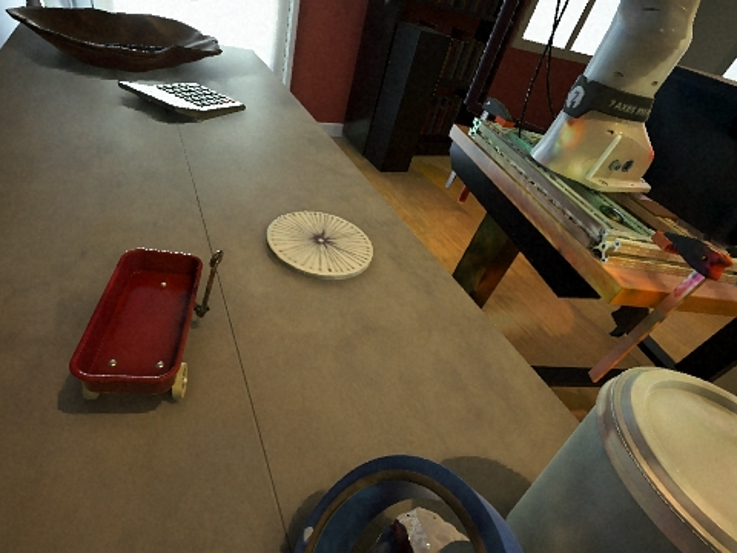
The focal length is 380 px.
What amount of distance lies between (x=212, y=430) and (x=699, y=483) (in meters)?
0.213

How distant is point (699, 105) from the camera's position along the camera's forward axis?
2.325 feet

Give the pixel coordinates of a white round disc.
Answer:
(289, 241)

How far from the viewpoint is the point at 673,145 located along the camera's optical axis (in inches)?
29.87

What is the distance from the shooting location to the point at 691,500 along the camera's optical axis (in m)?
0.118

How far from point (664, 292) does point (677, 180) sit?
35.7cm

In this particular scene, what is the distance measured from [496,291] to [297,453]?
65.10 inches

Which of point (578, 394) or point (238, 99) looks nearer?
point (238, 99)

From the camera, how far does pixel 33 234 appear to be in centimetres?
28.6

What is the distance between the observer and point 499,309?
1648mm

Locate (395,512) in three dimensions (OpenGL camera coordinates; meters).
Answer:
(0.014, -0.127, -0.205)

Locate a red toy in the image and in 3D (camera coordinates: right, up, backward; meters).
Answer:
(128, 341), at (-0.139, -0.037, -0.211)

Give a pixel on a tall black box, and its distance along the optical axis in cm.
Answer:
(430, 48), 205.2 cm

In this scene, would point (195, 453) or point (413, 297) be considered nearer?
point (195, 453)

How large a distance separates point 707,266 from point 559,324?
1270mm

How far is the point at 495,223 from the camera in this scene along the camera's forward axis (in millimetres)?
806

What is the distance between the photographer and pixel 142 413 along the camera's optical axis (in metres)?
0.207

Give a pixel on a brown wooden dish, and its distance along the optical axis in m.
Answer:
(77, 31), 0.618 m

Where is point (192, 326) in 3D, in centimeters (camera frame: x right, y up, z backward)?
(-12.4, -3.5, -26.0)

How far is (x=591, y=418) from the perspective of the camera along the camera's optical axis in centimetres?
15.8

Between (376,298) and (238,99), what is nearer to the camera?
(376,298)

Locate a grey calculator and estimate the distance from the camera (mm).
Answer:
(172, 96), 528 mm
